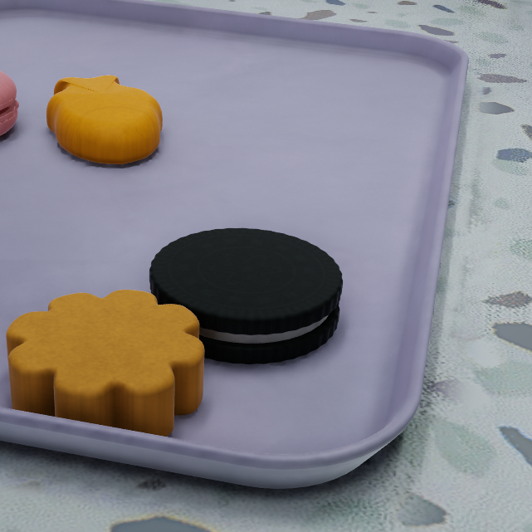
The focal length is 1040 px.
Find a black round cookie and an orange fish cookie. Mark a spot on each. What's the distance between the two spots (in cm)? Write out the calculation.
Black round cookie: at (229, 277), depth ≈ 24.3 cm
Orange fish cookie: at (115, 124), depth ≈ 32.4 cm
Difference in the image plane ≈ 6.4 cm
Depth difference = 32.4 - 24.3 = 8.1 cm
Total distance = √(difference in the image plane² + depth difference²) = √(6.4² + 8.1²) = 10.3 cm
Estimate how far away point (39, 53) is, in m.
0.42
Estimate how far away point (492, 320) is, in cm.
26.4
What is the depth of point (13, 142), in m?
0.34
